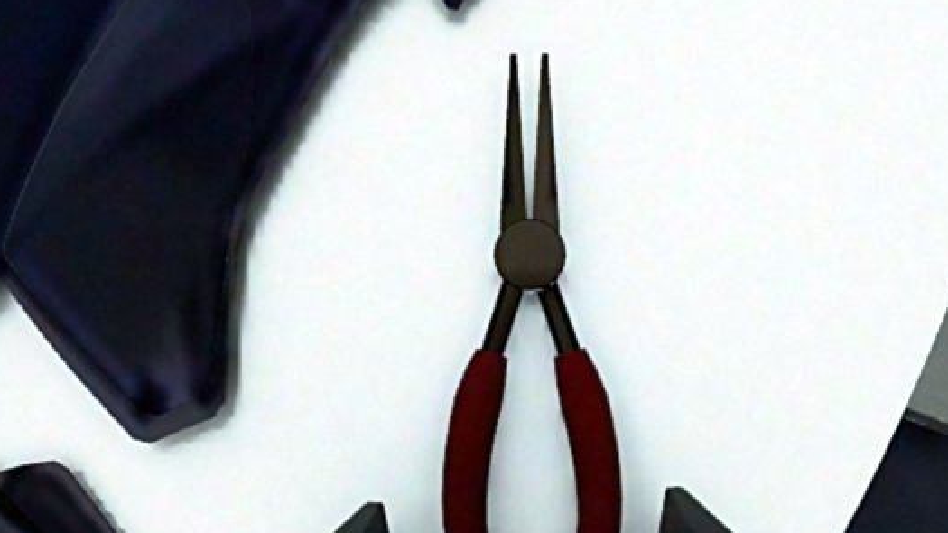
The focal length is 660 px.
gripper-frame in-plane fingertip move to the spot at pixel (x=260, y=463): 61 mm left, then 12 mm down
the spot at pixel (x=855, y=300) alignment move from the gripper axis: 76 mm right, then 21 mm up
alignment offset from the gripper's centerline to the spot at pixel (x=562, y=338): 8 mm right, then 16 mm up
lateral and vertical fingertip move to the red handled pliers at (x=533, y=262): 2 mm right, then 30 mm up
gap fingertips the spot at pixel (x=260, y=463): 69 mm
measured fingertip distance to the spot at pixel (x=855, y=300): 92 mm
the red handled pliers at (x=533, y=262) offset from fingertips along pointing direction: 42 mm
